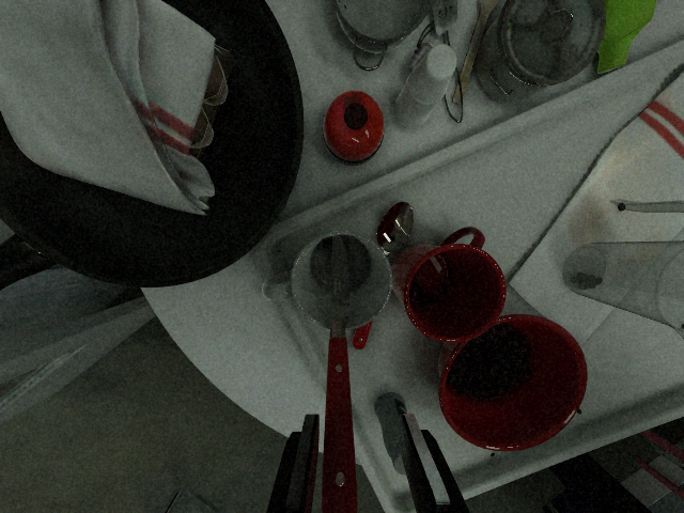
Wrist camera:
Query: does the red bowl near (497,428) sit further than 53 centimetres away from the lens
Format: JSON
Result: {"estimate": false}
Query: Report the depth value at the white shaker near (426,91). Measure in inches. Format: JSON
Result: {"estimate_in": 7.1}
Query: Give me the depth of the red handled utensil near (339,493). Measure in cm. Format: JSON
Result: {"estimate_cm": 9.5}
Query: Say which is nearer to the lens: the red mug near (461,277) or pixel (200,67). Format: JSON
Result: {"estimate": "pixel (200,67)"}
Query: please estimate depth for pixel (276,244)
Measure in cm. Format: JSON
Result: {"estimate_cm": 24.1}
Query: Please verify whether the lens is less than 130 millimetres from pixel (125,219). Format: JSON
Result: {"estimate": false}
